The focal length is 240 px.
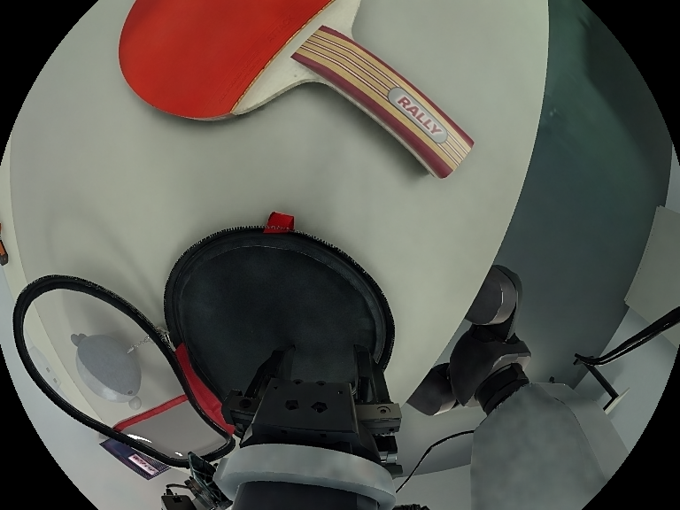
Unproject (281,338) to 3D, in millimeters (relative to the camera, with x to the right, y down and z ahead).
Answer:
(-44, 63, 172)

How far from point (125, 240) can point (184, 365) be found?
11.7cm

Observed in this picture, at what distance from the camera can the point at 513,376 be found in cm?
26.0

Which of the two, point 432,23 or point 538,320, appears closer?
point 432,23

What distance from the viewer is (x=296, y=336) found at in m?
0.171

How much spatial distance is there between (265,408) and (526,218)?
1.287 meters

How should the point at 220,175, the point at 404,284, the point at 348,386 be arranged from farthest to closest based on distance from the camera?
the point at 404,284 > the point at 220,175 > the point at 348,386

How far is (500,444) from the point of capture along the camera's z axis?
17.9 centimetres

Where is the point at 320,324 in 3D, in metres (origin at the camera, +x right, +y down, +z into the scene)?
(-0.014, 0.050, 0.167)

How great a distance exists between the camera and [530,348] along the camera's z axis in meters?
1.307

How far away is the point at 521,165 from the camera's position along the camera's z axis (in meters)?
0.129

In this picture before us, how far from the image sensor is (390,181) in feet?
0.437

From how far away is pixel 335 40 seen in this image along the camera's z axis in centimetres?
8.5

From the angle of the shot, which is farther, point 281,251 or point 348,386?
point 281,251

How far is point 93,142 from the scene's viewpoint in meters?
0.104

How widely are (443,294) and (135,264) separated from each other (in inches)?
9.48

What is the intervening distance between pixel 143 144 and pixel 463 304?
0.261 metres

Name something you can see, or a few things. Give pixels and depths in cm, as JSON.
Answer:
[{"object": "red table tennis paddle", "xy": [212, 46], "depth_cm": 8.2}]
